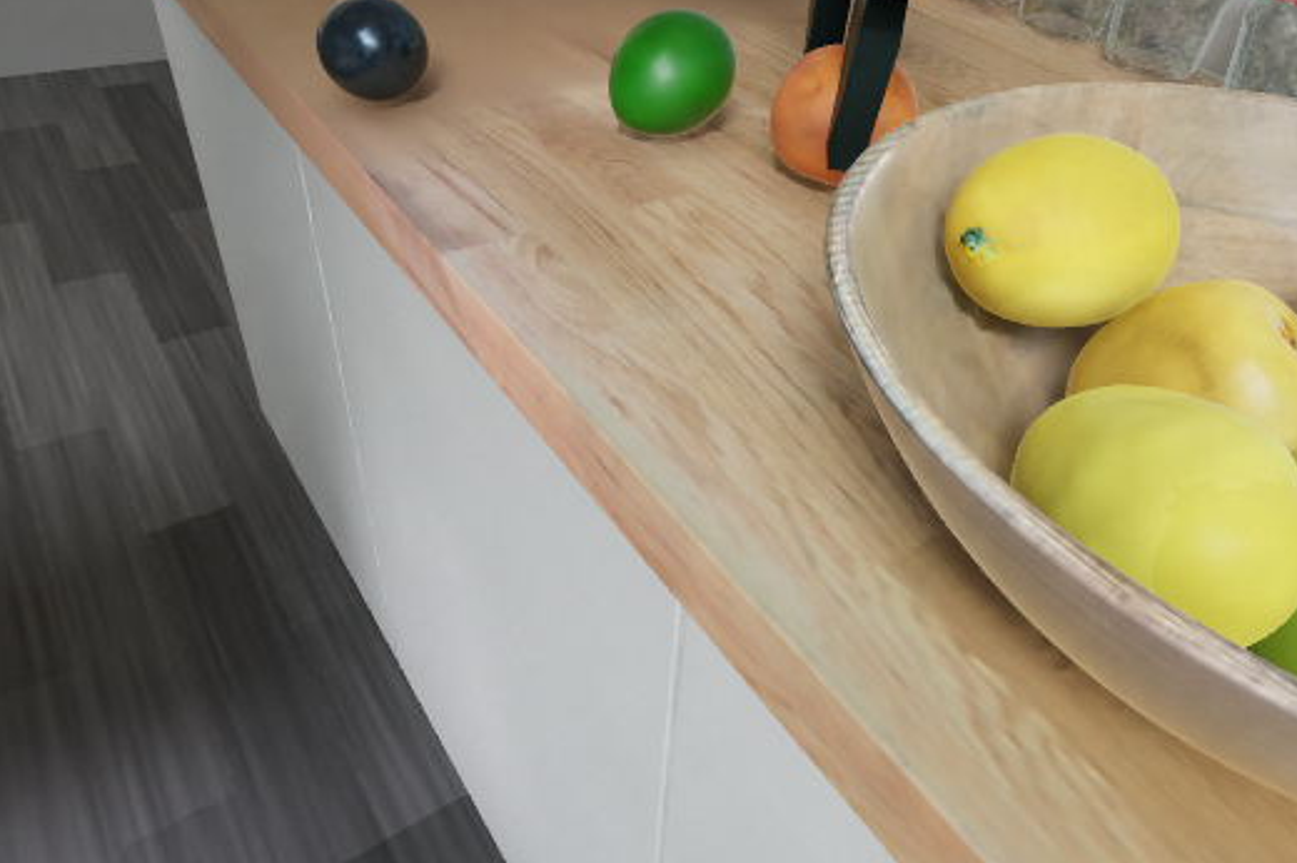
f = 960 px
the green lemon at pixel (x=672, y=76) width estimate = 7.0 cm
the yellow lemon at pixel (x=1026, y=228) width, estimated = 7.5 cm
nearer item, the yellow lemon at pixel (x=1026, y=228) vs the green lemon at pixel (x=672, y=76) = The yellow lemon
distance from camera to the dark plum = 51.1 cm
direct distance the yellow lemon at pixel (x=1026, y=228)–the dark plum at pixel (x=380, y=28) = 39.0 cm
